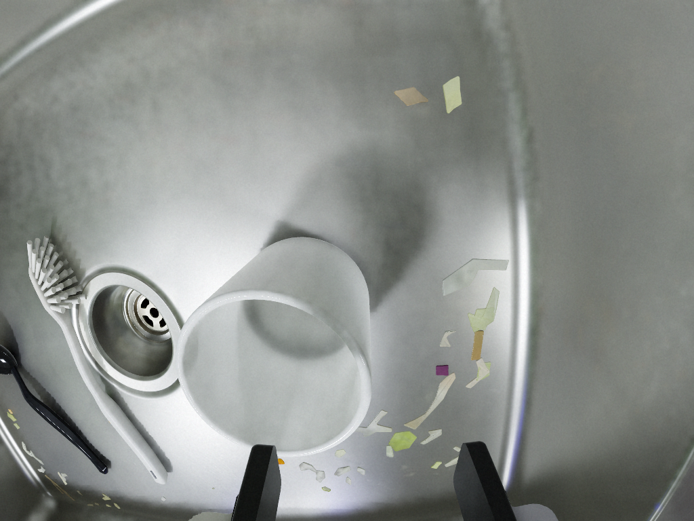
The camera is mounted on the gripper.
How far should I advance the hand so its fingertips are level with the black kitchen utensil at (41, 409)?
approximately 11.8 centimetres
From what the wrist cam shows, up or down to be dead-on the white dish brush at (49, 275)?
up
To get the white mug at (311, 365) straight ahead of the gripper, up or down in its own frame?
down
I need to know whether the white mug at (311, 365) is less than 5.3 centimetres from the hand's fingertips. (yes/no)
no
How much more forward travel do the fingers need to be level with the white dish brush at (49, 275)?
approximately 11.8 centimetres
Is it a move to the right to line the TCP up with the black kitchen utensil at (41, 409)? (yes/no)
no
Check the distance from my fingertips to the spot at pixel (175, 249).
approximately 19.1 centimetres
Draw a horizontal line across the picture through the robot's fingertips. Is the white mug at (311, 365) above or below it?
above
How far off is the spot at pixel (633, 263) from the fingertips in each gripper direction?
right: 11.6 centimetres; up: 5.9 centimetres; forward: 2.9 centimetres
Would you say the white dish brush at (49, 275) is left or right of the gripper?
left
